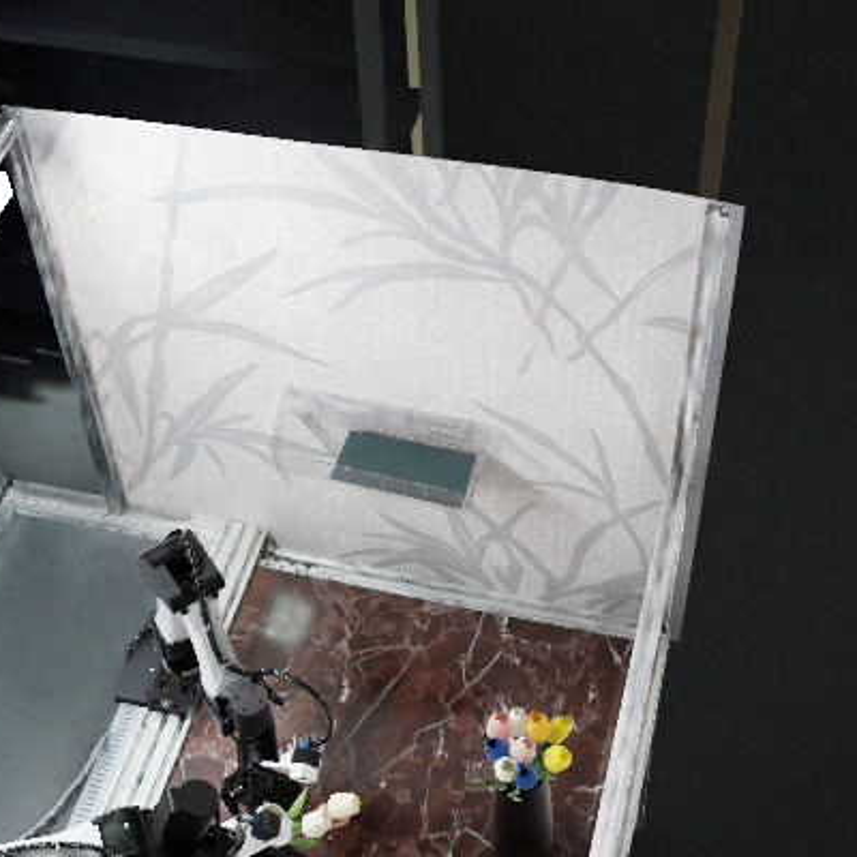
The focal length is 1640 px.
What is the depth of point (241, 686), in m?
2.460
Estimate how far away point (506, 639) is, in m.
2.824
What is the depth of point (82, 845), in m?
2.123
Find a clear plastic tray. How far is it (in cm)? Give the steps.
Position in the image: (318, 440)
Edges: (274, 425), (479, 472)
Size in pixels = √((479 - 274)² + (472 - 425)²) = 210 px
Actual size ≈ 34.6 cm
Depth = focal length × actual size / size in pixels = 1640 × 34.6 / 210 = 270.2 cm
